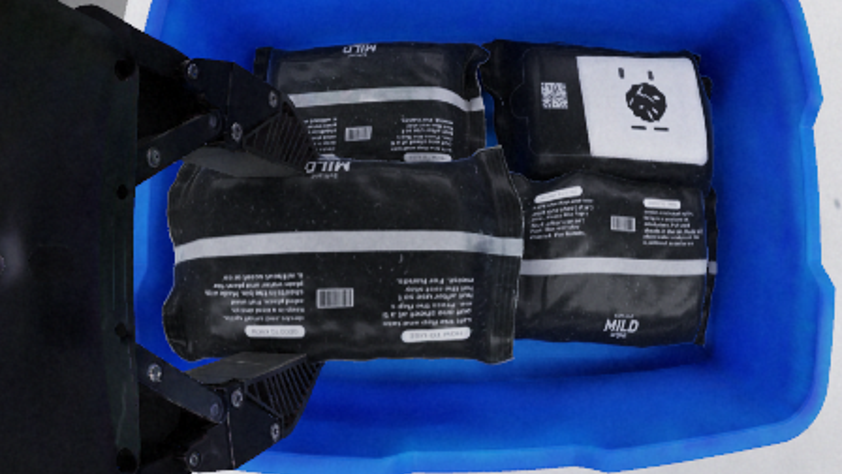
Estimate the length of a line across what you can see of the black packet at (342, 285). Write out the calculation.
Real span ≈ 7.1 cm
Edge pixels: (342, 360), (343, 158)
Apparent span = √((343 − 342)² + (360 − 158)²) = 202 px
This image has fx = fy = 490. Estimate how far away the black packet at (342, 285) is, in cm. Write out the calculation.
Distance from the camera = focal length × real span ÷ apparent span = 490 × 7.1 ÷ 202 = 17.2 cm
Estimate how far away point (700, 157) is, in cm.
22.8
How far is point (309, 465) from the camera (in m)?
0.174
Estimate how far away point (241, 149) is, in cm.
12.4
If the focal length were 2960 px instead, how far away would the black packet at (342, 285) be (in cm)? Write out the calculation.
Distance from the camera = focal length × real span ÷ apparent span = 2960 × 7.1 ÷ 202 = 104.0 cm
